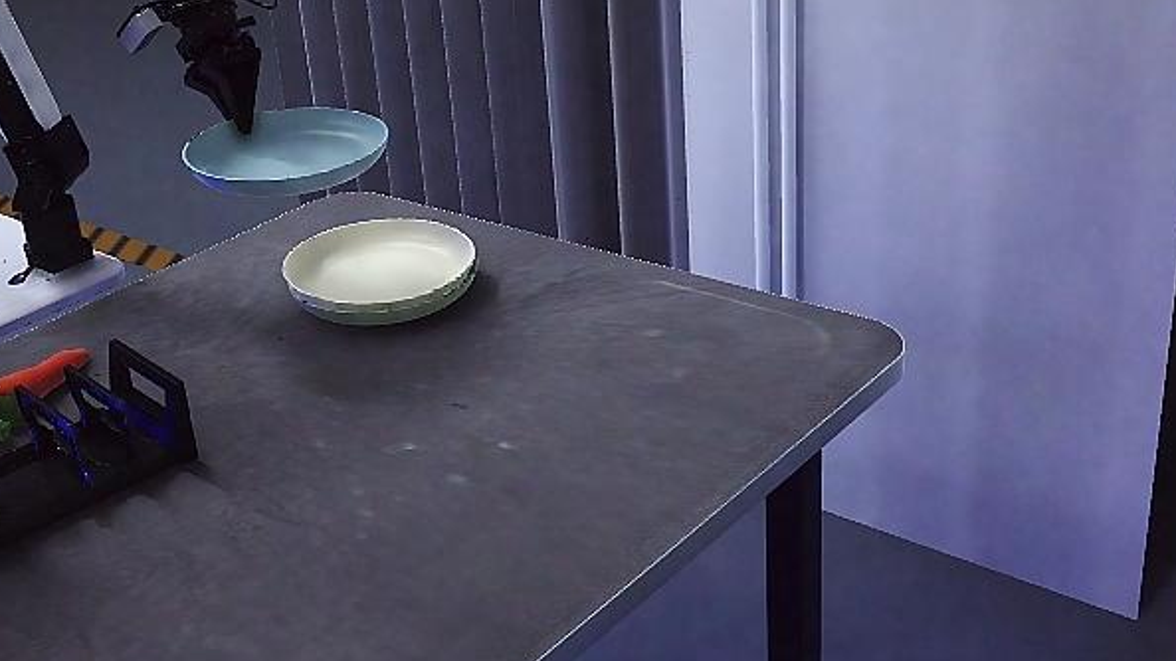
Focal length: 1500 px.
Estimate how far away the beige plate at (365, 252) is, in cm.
153.9
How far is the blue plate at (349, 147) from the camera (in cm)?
143.3
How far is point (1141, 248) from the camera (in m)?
1.906
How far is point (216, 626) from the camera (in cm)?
107.3
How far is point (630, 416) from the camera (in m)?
1.283
